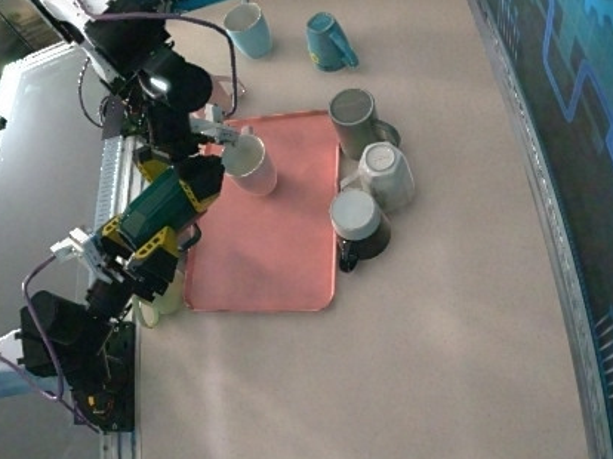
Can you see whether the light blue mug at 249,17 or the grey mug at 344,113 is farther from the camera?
the light blue mug
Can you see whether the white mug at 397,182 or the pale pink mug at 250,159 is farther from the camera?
the pale pink mug
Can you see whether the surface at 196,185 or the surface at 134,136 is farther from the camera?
the surface at 134,136
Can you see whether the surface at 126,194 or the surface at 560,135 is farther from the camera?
the surface at 126,194
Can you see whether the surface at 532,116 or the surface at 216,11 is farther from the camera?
the surface at 216,11
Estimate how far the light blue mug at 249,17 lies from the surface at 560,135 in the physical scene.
67.0 cm
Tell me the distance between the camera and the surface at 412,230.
83.5 cm
